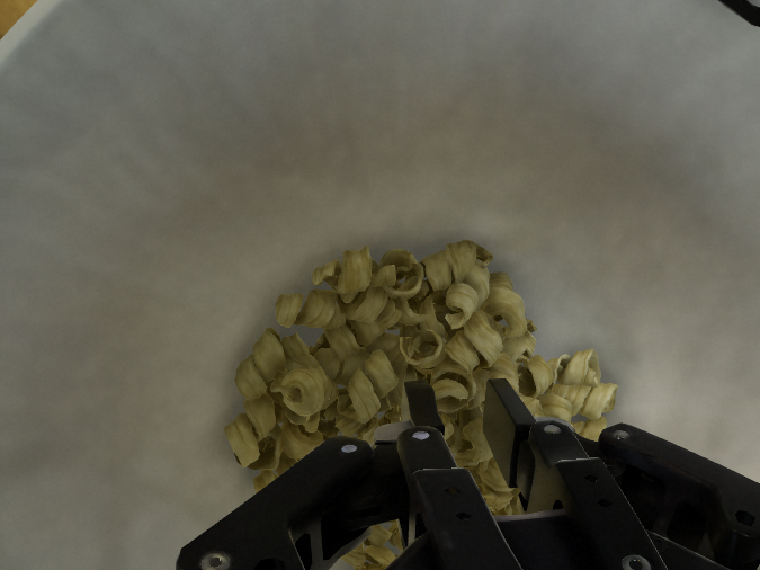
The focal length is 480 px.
(1) How much further along its pointing direction must the tool tip go to reach the level of the dry pasta seen at (367, 393)? A rough figure will do.
Solution: 2 centimetres
(2) What is the full left/right, up/down, forward/back move of the jaws toward pixel (215, 352)? A rough figure will do.
Solution: 9 centimetres left, 2 centimetres up and 1 centimetre forward
(3) What would it take, sideways and vertically, for the arm to point at pixel (393, 299)? A rough figure will do.
Solution: 2 centimetres left and 3 centimetres up
(4) Are the gripper and the dry pasta seen at (367, 393) aligned to within 1 centimetre? Return a boolean.
Solution: false
(5) Which way is pixel (474, 441), left or right of the gripper jaws?
Solution: right
